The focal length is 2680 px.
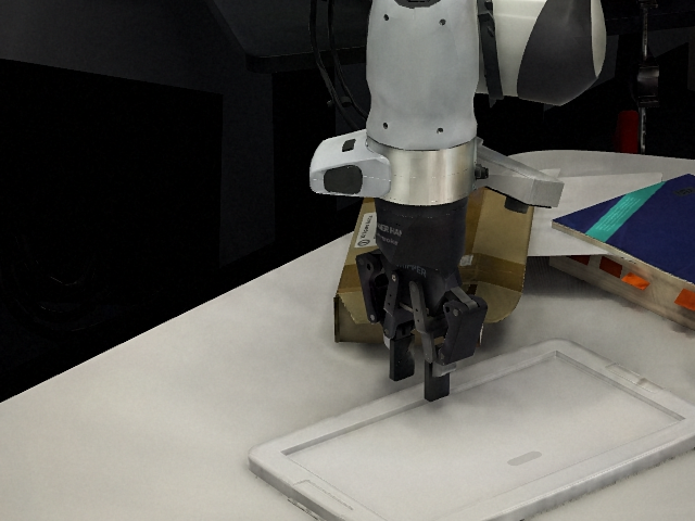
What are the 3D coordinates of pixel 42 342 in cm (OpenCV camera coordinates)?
(-41.9, 11.3, 368.4)

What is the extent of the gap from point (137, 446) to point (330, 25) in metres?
0.416

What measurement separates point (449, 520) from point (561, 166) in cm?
72.3

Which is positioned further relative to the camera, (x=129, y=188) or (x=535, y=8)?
(x=129, y=188)

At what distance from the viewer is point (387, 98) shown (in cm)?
205.5

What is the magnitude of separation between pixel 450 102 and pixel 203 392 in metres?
0.349

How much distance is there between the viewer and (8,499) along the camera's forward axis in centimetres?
206.6

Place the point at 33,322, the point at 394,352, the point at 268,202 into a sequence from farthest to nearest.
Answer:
1. the point at 268,202
2. the point at 33,322
3. the point at 394,352

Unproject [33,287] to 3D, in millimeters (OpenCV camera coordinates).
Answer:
(-379, 32, 3231)

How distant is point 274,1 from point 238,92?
116.0cm

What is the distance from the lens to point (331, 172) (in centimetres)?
208.8

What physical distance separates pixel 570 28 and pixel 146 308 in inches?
49.90

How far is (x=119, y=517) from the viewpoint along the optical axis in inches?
80.30

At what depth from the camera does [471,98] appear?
6.803 ft

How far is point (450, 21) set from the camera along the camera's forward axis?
2.026 m

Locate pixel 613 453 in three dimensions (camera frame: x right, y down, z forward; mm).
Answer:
(207, 151, 2094)

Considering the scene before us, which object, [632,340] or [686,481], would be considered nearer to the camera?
[686,481]

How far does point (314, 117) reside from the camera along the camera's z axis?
12.217 ft

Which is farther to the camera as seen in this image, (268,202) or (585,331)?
(268,202)

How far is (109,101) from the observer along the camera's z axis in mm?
3319

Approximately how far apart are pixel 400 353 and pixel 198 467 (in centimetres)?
20.2

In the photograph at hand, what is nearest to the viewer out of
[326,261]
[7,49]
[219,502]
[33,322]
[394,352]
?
[219,502]

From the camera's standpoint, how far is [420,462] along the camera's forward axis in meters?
2.095
